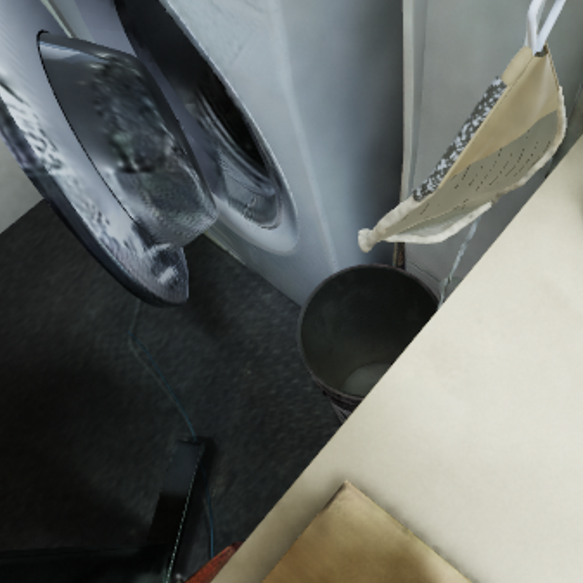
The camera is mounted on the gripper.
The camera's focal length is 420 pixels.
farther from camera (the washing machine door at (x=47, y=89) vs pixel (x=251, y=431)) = pixel (x=251, y=431)
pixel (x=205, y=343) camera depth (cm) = 133.0
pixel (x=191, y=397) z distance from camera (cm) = 124.9
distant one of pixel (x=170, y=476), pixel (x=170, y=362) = pixel (x=170, y=362)
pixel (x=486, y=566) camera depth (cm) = 15.4
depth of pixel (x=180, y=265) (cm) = 99.8
